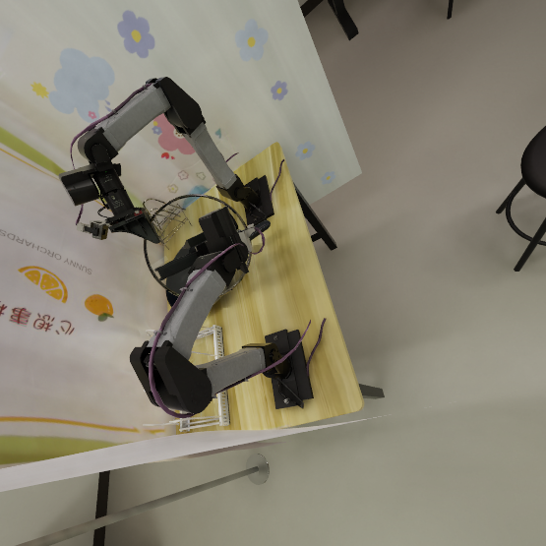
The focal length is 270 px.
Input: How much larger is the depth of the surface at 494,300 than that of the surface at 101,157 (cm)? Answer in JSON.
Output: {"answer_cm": 57.4}
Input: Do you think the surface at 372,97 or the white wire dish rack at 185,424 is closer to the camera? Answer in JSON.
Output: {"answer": "white wire dish rack at 185,424"}
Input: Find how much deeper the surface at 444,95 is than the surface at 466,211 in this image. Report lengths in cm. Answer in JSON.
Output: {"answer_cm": 31.5}
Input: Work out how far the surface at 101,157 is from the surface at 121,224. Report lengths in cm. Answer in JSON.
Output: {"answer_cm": 15.3}
